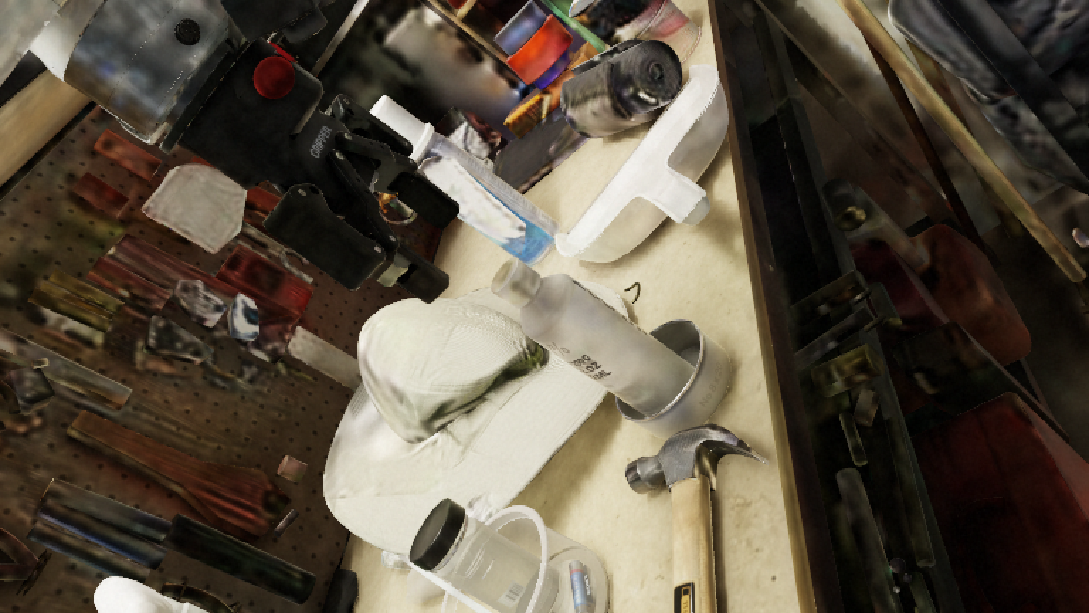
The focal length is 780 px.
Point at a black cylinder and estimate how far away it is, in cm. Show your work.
Location: (592, 98)
Endpoints: (604, 52), (640, 124)
Size in the image = √((640 - 604)² + (124 - 52)²) = 80 px
Actual size ≈ 9.5 cm
Distance from the camera = focal length · actual size / size in the image = 780 · 9.5 / 80 = 92.6 cm
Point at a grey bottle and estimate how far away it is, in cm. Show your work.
Location: (599, 354)
Endpoints: (583, 373), (624, 316)
Size in the image = √((624 - 583)² + (373 - 316)²) = 70 px
Actual size ≈ 4.9 cm
Distance from the camera = focal length · actual size / size in the image = 780 · 4.9 / 70 = 54.6 cm
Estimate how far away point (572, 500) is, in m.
0.627
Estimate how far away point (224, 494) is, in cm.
85.5
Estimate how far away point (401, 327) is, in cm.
72.4
